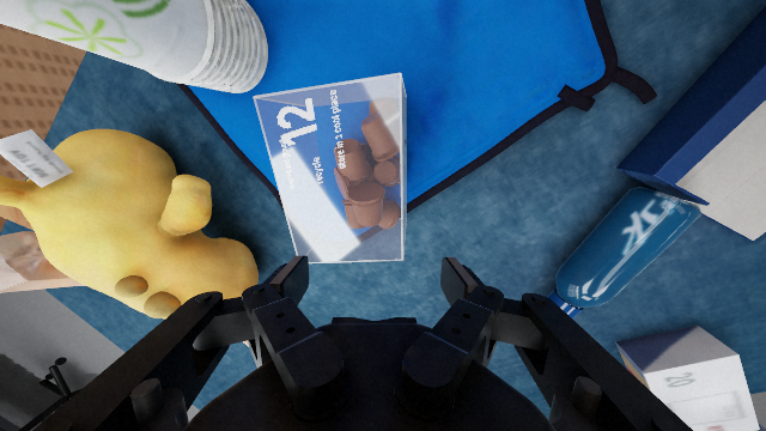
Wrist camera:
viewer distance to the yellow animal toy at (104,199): 177 mm
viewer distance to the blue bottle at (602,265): 185 mm
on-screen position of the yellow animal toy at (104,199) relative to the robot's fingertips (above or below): Above
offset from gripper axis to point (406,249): Right by 33 mm; down by 25 mm
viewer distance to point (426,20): 168 mm
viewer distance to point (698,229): 199 mm
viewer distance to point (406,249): 246 mm
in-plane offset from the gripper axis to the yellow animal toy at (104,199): Left by 215 mm; up by 40 mm
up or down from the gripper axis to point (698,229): Up
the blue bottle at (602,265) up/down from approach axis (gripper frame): Down by 15 mm
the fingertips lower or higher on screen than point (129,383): Higher
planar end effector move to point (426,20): Right by 39 mm; up by 172 mm
